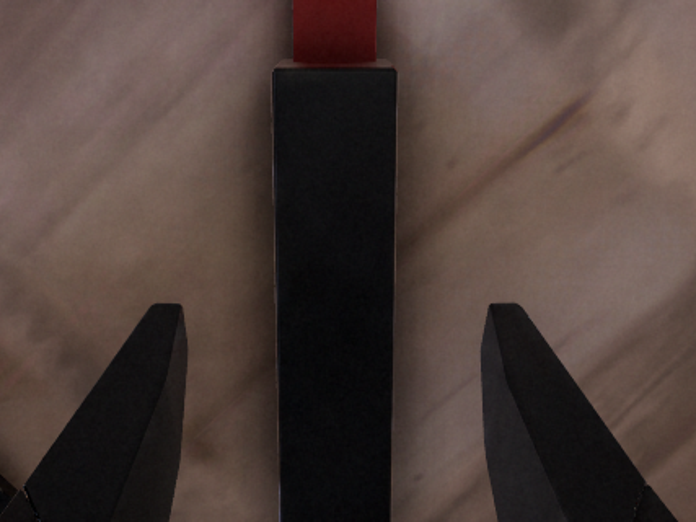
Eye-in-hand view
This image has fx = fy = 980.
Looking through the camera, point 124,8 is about 17.0 centimetres away.
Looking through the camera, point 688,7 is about 17.1 centimetres away.
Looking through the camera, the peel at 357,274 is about 16.2 centimetres away.
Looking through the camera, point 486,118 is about 17.6 centimetres away.
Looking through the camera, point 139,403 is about 11.4 centimetres away.
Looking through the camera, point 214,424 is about 19.1 centimetres away.
